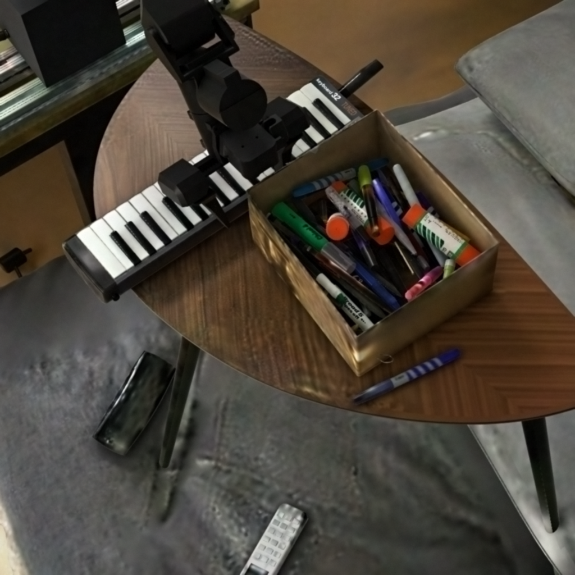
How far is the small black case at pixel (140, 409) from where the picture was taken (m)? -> 2.06 m
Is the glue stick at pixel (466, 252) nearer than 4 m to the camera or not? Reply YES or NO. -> YES
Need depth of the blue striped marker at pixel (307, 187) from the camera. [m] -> 1.62 m
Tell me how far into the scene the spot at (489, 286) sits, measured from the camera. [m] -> 1.59 m
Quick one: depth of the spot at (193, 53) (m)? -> 1.51 m
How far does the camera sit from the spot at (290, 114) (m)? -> 1.58 m
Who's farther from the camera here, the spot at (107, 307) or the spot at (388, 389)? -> the spot at (107, 307)
